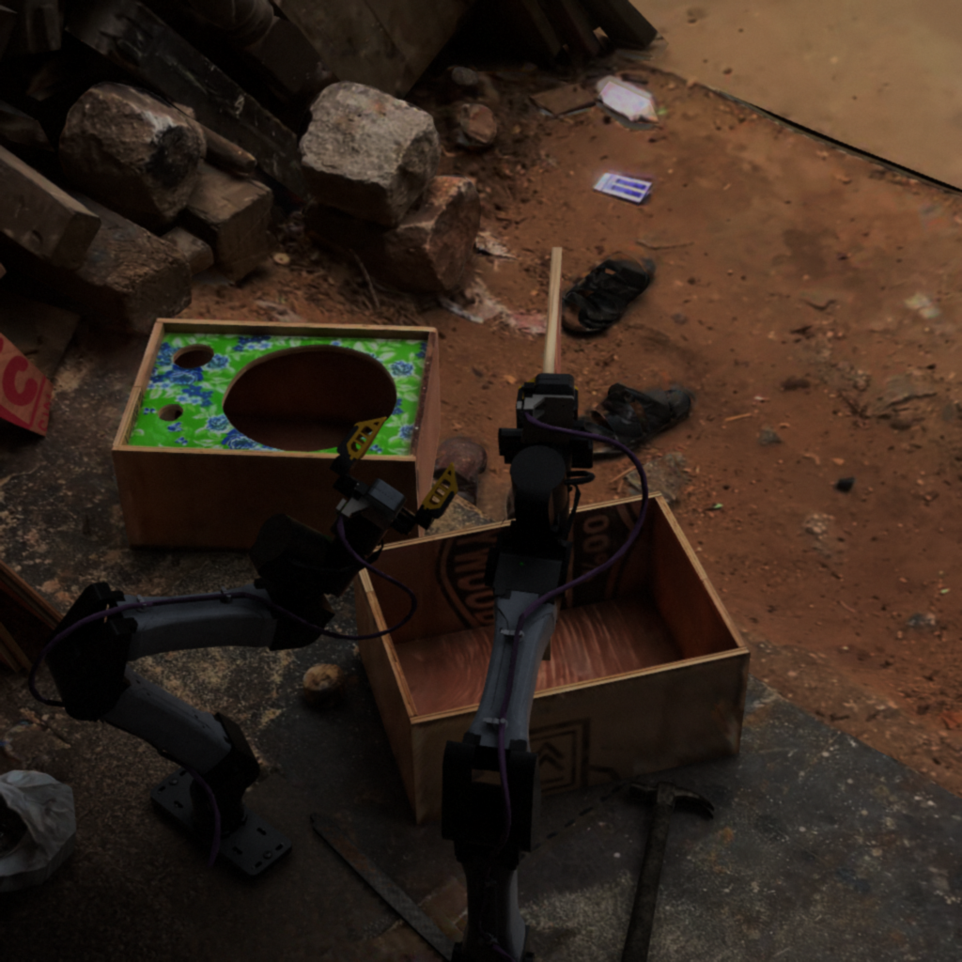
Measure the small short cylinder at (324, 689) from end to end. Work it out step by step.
Actual span ≈ 6.0 cm
Edge pixels: (324, 663), (324, 707)
Span in pixels = 707 - 663 = 44 px
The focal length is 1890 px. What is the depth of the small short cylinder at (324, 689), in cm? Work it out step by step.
Distance = focal length · actual span / span in pixels = 1890 · 6.0 / 44 = 257.7 cm
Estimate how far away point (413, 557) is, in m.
2.512
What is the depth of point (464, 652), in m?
2.595
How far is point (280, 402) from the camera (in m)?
2.965
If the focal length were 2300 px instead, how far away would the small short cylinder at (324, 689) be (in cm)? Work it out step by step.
Distance = focal length · actual span / span in pixels = 2300 · 6.0 / 44 = 313.6 cm
